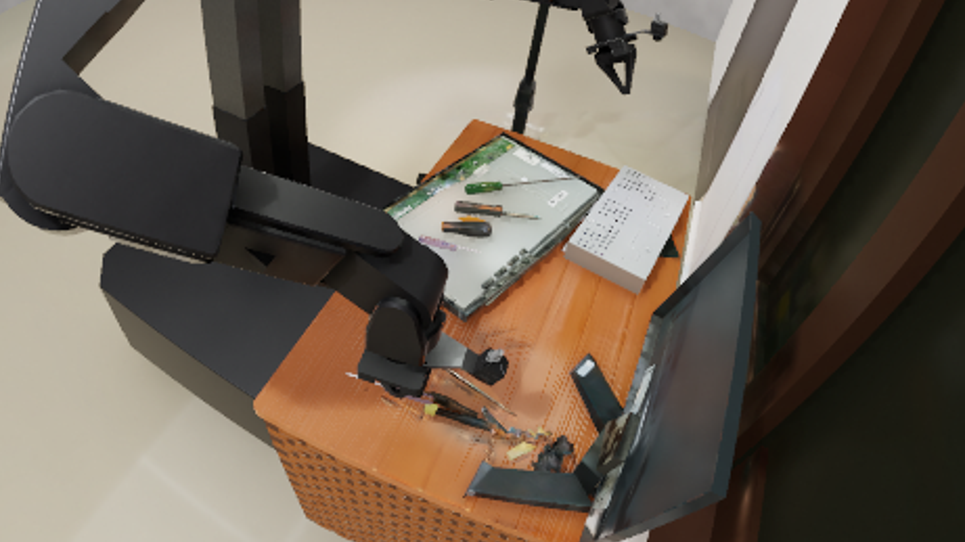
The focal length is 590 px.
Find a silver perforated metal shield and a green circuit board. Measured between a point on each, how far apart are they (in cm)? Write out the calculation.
Silver perforated metal shield: pixel (641, 216), depth ~ 95.6 cm
Green circuit board: pixel (455, 174), depth ~ 98.1 cm
Difference in the image plane ~ 31.8 cm
Depth difference = 98.1 - 95.6 = 2.5 cm
Distance = sqrt(difference in the image plane**2 + depth difference**2) = sqrt(31.8**2 + 2.5**2) = 31.9 cm
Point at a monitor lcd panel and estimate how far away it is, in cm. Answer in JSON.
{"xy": [469, 289], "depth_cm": 80.6}
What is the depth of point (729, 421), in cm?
44.7
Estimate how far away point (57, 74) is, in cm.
30.6
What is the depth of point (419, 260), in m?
0.50
